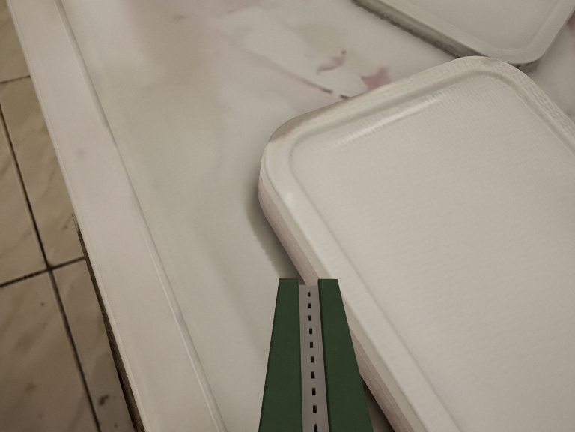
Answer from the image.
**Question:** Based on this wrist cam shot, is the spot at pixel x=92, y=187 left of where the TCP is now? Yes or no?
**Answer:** yes

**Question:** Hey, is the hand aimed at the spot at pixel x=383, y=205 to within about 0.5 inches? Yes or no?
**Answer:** no

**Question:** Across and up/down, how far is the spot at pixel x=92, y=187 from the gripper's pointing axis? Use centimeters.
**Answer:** You'd move 8.1 centimeters to the left and 1.0 centimeters down.

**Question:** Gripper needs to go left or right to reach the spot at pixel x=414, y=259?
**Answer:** The spot at pixel x=414, y=259? right.

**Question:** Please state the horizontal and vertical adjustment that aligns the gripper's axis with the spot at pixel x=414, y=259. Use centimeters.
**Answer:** To line the gripper up with the spot at pixel x=414, y=259 in its own frame, it should move 3.9 centimeters to the right and 2.1 centimeters down.

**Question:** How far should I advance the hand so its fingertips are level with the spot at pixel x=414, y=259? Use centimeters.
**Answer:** Around 5.6 centimeters to go.

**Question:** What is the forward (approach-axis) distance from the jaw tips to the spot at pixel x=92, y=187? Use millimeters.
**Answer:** Looks like 89 millimeters.

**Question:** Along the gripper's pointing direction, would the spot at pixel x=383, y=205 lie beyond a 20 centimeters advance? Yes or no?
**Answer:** no

